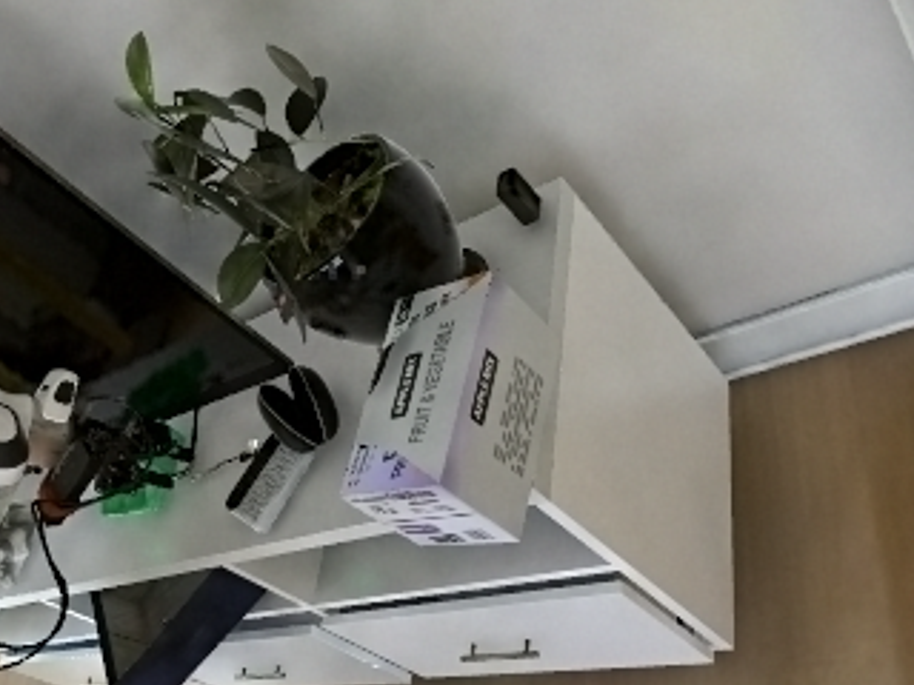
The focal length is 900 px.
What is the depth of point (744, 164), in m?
1.208
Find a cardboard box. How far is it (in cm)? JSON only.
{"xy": [415, 475], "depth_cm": 88.1}
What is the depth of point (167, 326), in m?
1.292
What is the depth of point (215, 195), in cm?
87.0
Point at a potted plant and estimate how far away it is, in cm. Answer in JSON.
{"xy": [389, 221], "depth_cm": 99.2}
